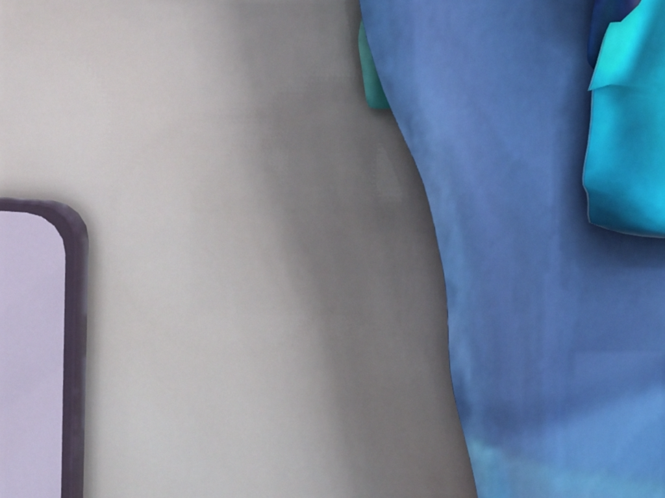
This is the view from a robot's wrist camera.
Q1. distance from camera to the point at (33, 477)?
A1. About 17.8 cm from the camera.

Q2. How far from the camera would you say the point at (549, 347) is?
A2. About 14.3 cm.

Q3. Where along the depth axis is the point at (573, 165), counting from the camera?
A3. Estimated at 13.9 cm.

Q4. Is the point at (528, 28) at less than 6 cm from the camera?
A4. nope

